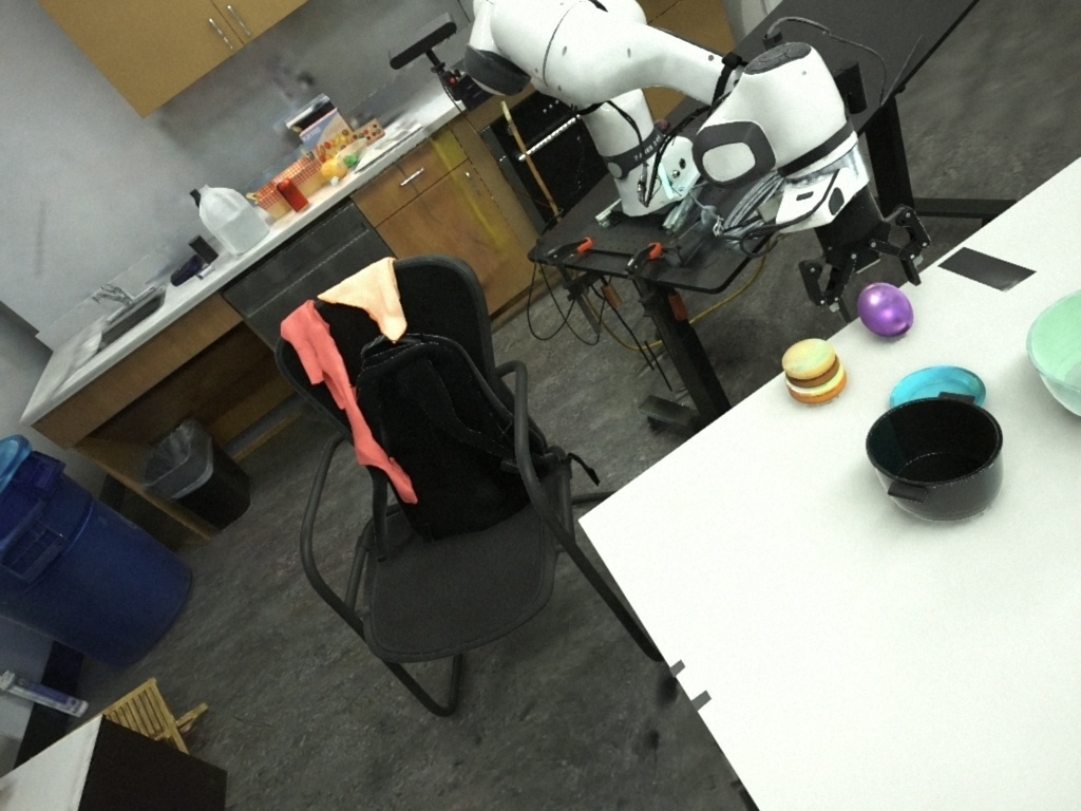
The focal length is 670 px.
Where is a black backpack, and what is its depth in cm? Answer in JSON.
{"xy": [450, 450], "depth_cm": 145.9}
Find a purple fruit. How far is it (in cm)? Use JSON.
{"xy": [876, 304], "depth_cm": 86.1}
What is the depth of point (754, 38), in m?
1.89
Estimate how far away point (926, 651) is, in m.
0.62
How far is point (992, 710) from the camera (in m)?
0.57
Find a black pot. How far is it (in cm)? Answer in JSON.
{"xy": [948, 453], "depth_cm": 73.7}
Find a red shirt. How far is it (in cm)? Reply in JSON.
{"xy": [309, 351], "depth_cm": 151.6}
